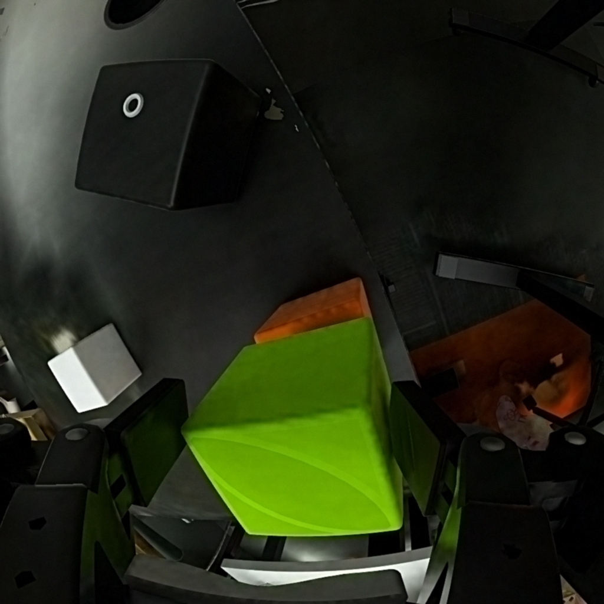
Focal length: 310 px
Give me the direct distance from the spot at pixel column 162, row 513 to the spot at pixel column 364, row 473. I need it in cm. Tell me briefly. 42.0 cm
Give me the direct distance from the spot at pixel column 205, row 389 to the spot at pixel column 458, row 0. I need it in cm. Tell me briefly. 128.0 cm
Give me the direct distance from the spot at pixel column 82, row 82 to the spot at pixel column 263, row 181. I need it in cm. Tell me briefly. 21.3 cm
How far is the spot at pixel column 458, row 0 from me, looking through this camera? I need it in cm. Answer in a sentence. The depth is 59.0 cm.
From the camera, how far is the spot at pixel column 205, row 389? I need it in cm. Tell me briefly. Roughly 24.2 cm.
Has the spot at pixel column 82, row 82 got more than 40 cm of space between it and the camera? no
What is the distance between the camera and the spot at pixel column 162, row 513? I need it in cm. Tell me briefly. Around 33.4 cm.
